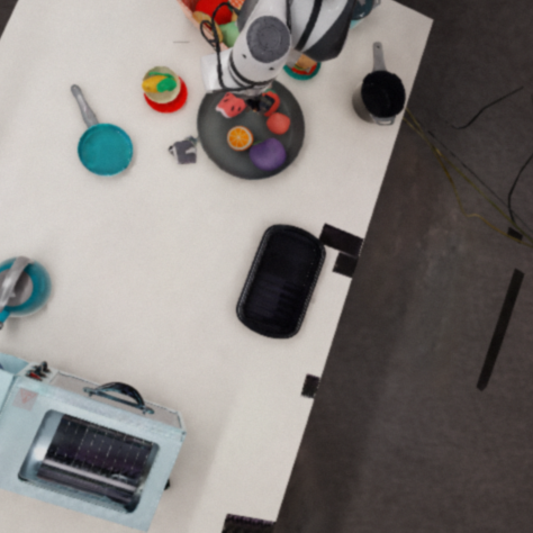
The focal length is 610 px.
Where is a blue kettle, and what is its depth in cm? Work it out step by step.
Position in the image: (36, 298)
Endpoints: (1, 261), (27, 314)
Size in the image = √((27 − 1)² + (314 − 261)²) = 59 px
Real size ≈ 12.0 cm
Depth = focal length × real size ÷ size in the image = 610 × 12.0 ÷ 59 = 124.1 cm
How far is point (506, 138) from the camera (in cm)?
249.2
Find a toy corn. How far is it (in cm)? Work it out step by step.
Position in the image: (150, 86)
Endpoints: (142, 82), (176, 82)
Size in the image = 176 − 142 = 34 px
Real size ≈ 7.3 cm
Depth = focal length × real size ÷ size in the image = 610 × 7.3 ÷ 34 = 131.0 cm
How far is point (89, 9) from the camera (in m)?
1.351
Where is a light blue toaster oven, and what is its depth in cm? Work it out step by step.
Position in the image: (12, 397)
Endpoints: (21, 494), (57, 369)
Size in the image = √((57 − 21)² + (494 − 369)²) = 130 px
Real size ≈ 23.3 cm
Depth = focal length × real size ÷ size in the image = 610 × 23.3 ÷ 130 = 109.3 cm
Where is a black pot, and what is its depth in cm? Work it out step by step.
Position in the image: (382, 87)
Endpoints: (364, 78), (405, 95)
Size in the image = √((405 − 364)² + (95 − 78)²) = 44 px
Real size ≈ 10.9 cm
Depth = focal length × real size ÷ size in the image = 610 × 10.9 ÷ 44 = 151.1 cm
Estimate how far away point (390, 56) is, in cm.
153.9
